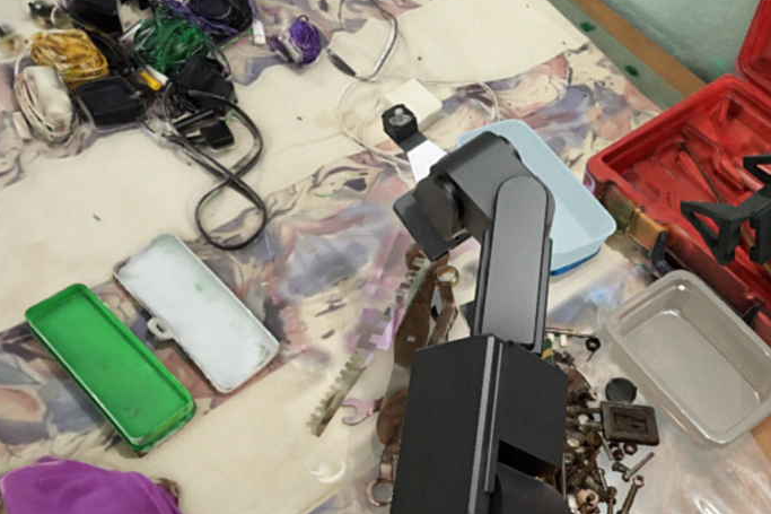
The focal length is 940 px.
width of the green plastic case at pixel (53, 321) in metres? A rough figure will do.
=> 0.07 metres, roughly.
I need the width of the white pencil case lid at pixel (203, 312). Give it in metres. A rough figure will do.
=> Something like 0.09 metres.
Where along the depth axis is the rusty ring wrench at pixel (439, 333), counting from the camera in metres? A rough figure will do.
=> It's 1.01 metres away.
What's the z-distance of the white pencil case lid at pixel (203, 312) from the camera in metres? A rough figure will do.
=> Roughly 1.01 metres from the viewpoint.
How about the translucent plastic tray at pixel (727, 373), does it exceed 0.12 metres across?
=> Yes.
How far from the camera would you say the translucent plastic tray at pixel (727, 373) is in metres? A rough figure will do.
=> Roughly 1.03 metres.
